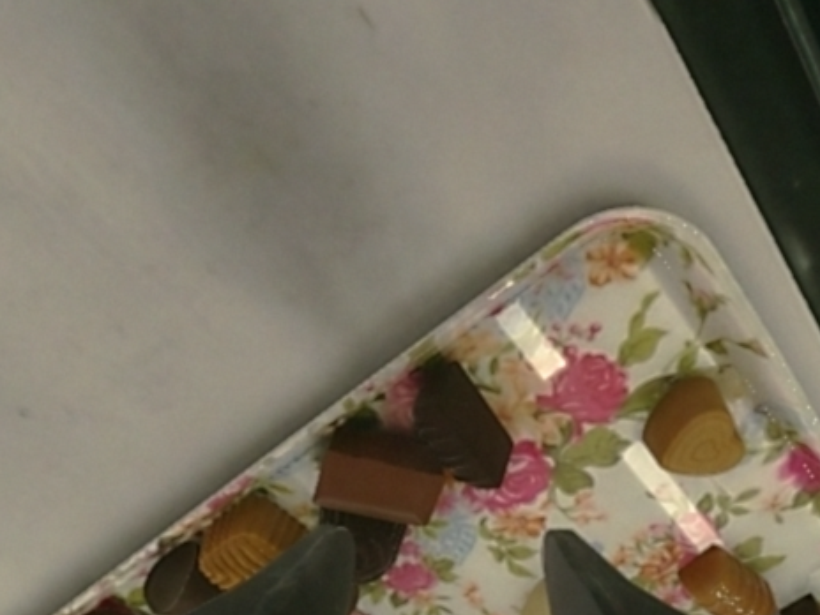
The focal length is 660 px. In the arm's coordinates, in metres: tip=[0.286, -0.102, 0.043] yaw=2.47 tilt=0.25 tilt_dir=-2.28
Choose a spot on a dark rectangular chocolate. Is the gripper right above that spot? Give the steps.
Dark rectangular chocolate: at (453, 403)
Where the gripper would land: (448, 411)
Offset right in the image ≈ 0.001 m
Offset up in the image ≈ 0.000 m
Image right, in the arm's axes = (cos(yaw), sin(yaw)) = (cos(2.47), sin(2.47)) = (-0.783, 0.622)
Image up, in the arm's axes = (-sin(yaw), cos(yaw)) = (-0.622, -0.783)
Move = offset right × image right + offset up × image up = 0.001 × (-0.783, 0.622) + 0.000 × (-0.622, -0.783) = (-0.001, 0.001) m
New position = tip + move = (0.286, -0.102) + (-0.001, 0.001) = (0.285, -0.101) m
Length of the move = √((-0.001)² + 0.001²) = 0.001 m
Lined up (within 0.02 m)? 0.001 < 0.02, so yes
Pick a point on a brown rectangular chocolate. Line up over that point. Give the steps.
Brown rectangular chocolate: at (403, 476)
Where the gripper would land: (448, 411)
Offset right in the image ≈ -0.013 m
Offset up in the image ≈ -0.026 m
Image right, in the arm's axes = (cos(yaw), sin(yaw)) = (cos(2.47), sin(2.47)) = (-0.783, 0.622)
Image up, in the arm's axes = (-sin(yaw), cos(yaw)) = (-0.622, -0.783)
Move = offset right × image right + offset up × image up = -0.013 × (-0.783, 0.622) + (-0.026) × (-0.622, -0.783) = (0.026, 0.012) m
New position = tip + move = (0.286, -0.102) + (0.026, 0.012) = (0.312, -0.090) m
Length of the move = √(0.026² + 0.012²) = 0.029 m
Already lined up (within 0.02 m)? 0.029 ≥ 0.02, so no
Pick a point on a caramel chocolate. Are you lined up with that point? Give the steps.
Caramel chocolate: at (711, 580)
Where the gripper would land: (448, 411)
Offset right in the image ≈ 0.088 m
Offset up in the image ≈ -0.073 m
Image right, in the arm's axes = (cos(yaw), sin(yaw)) = (cos(2.47), sin(2.47)) = (-0.783, 0.622)
Image up, in the arm's axes = (-sin(yaw), cos(yaw)) = (-0.622, -0.783)
Move = offset right × image right + offset up × image up = 0.088 × (-0.783, 0.622) + (-0.073) × (-0.622, -0.783) = (-0.023, 0.112) m
New position = tip + move = (0.286, -0.102) + (-0.023, 0.112) = (0.263, 0.010) m
Length of the move = √((-0.023)² + 0.112²) = 0.114 m
Lined up (within 0.02 m)? 0.114 ≥ 0.02, so no
